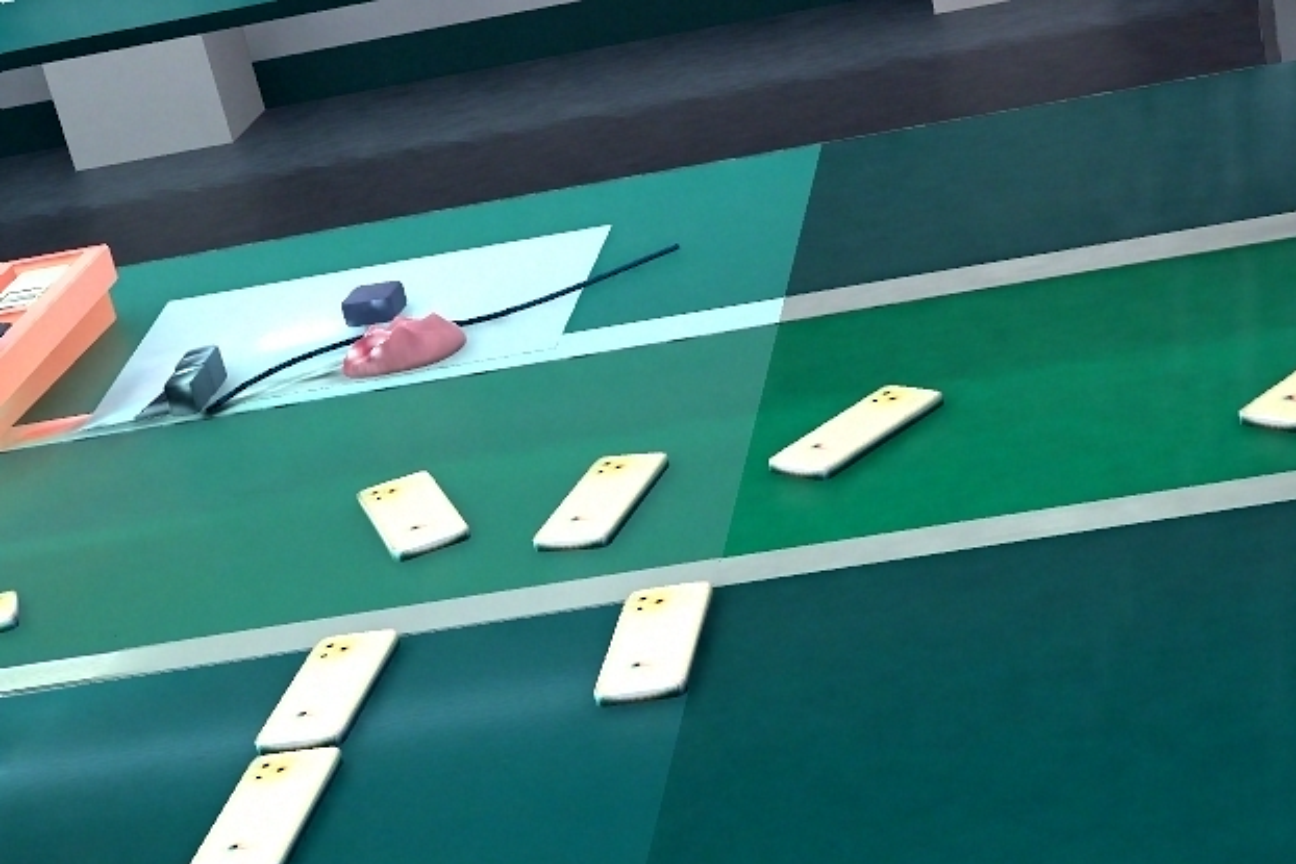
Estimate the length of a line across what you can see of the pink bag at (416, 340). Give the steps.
True size: about 9.0 cm
Edge pixels: (346, 355), (464, 331)
Size in pixels = sqrt((464 - 346)^2 + (355 - 331)^2) = 120 px
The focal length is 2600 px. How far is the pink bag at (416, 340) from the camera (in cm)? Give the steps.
Distance = focal length * true size / size in pixels = 2600 * 9.0 / 120 = 195.0 cm
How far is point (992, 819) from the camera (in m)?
1.175
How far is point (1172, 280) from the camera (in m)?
1.780
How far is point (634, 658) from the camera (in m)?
1.384
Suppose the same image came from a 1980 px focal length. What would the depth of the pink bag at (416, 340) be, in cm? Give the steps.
Distance = focal length * true size / size in pixels = 1980 * 9.0 / 120 = 148.5 cm
